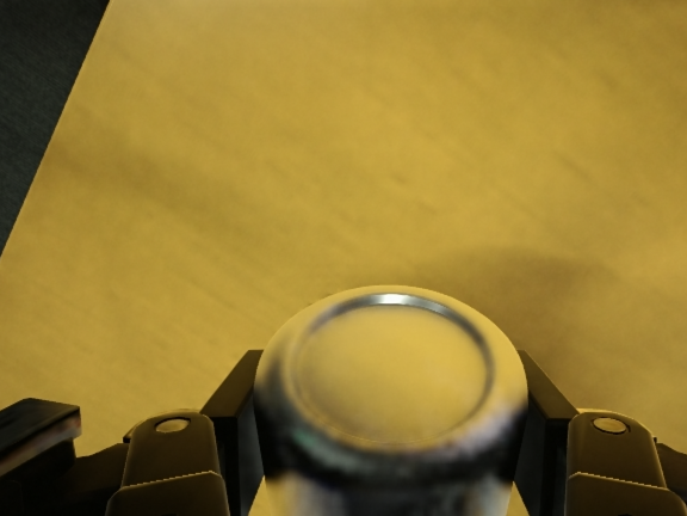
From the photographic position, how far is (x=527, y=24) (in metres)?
0.142

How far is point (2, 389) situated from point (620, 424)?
24.3cm

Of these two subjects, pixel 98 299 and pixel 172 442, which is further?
pixel 98 299

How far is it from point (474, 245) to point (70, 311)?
154 mm

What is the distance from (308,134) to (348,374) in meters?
0.091

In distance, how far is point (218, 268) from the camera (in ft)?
0.623

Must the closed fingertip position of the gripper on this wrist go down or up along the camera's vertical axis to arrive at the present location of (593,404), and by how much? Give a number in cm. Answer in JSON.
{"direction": "down", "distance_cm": 2.6}

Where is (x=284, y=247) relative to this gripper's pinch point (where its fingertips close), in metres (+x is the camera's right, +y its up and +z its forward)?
(-0.031, 0.034, 0.056)

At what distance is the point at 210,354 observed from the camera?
207 mm

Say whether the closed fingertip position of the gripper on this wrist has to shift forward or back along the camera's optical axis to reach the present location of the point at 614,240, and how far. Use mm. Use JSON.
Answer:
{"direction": "forward", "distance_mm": 38}

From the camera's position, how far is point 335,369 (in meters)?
0.099

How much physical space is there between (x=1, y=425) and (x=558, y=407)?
0.278ft

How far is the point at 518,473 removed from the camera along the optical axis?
3.93 inches

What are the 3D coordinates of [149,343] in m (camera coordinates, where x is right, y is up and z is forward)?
(-0.075, -0.033, 0.209)

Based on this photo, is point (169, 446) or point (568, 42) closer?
point (169, 446)

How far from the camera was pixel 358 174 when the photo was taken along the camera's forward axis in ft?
0.550

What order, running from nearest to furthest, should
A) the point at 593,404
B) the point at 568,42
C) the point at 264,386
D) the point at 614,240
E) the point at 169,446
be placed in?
the point at 169,446
the point at 264,386
the point at 568,42
the point at 614,240
the point at 593,404

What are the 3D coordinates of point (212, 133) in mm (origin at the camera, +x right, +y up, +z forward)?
(-41, 40, 169)

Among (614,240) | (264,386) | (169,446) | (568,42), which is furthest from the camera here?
(614,240)

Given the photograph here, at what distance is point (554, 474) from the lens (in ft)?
0.279

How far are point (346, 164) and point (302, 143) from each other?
0.015 meters

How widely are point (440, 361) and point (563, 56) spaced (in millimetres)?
100

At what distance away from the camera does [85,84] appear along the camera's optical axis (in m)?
0.168

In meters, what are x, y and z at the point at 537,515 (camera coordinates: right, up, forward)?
(0.034, -0.045, 0.088)

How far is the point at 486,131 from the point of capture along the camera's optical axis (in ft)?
0.512

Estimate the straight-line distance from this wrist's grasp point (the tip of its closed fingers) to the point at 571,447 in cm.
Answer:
6.0

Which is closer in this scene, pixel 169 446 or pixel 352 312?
pixel 169 446
